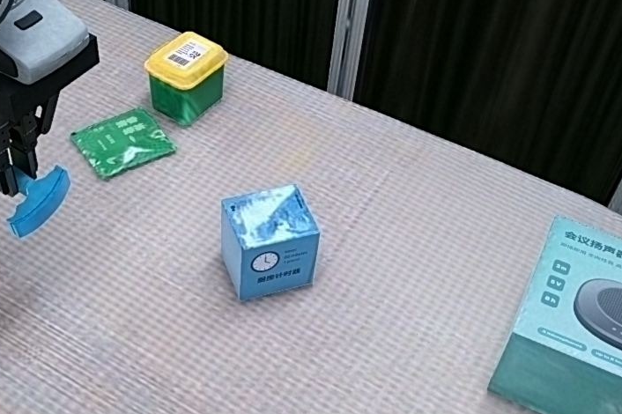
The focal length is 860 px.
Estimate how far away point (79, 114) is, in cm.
103.9
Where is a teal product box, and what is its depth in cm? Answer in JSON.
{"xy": [601, 345], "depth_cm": 75.8}
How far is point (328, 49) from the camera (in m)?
1.53
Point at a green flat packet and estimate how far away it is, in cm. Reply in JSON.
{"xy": [122, 134], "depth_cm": 101.0}
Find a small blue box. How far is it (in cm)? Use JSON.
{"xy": [276, 225], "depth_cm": 83.6}
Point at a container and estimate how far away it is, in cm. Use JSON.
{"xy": [196, 82], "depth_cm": 99.8}
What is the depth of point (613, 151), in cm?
167.8
